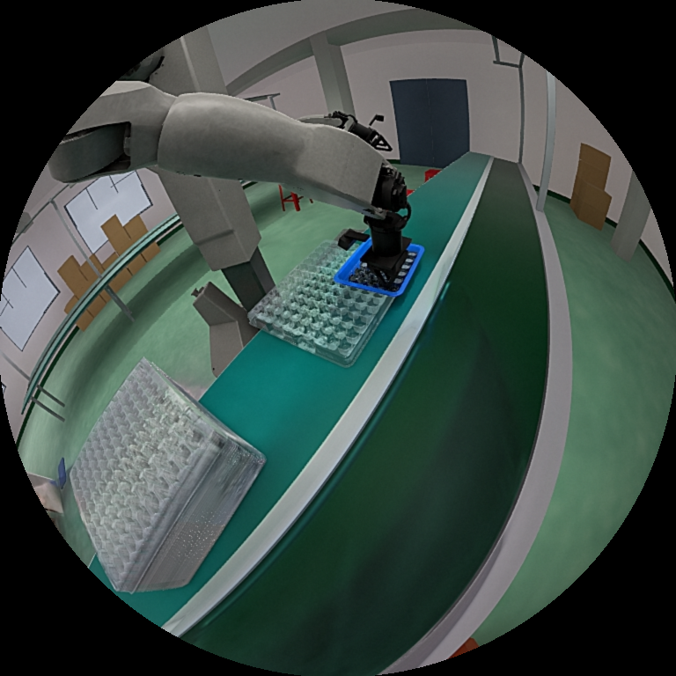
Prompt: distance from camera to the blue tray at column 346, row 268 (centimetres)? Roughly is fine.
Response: 58

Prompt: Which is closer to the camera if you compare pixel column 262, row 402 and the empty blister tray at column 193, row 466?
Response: empty blister tray at column 193, row 466

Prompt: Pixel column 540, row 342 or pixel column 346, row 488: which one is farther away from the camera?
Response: pixel column 540, row 342

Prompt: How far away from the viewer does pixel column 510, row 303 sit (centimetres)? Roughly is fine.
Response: 48

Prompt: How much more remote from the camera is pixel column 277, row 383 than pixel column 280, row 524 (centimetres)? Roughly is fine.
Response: 17

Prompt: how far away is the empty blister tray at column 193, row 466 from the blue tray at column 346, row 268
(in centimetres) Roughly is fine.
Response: 53

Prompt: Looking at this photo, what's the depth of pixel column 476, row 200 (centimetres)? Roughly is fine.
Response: 88

